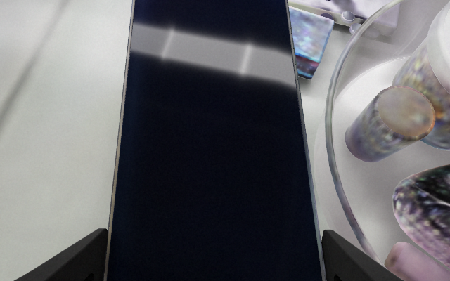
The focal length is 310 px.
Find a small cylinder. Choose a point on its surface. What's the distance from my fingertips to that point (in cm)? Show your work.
Where the fingertips would meet: pixel (215, 242), depth: about 11.0 cm
Small cylinder: pixel (380, 121), depth: about 15.0 cm
Ahead = object depth - fingertip depth = 15.0 - 11.0 = 4.0 cm
Right of the fingertips: about 7.9 cm
Down from the fingertips: about -4.6 cm
Distance = sqrt(ahead^2 + right^2 + down^2) = sqrt(4.0^2 + 7.9^2 + (-4.6)^2) = 10.0 cm
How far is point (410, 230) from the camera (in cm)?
15.9
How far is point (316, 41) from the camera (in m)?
0.195
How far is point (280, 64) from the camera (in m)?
0.134
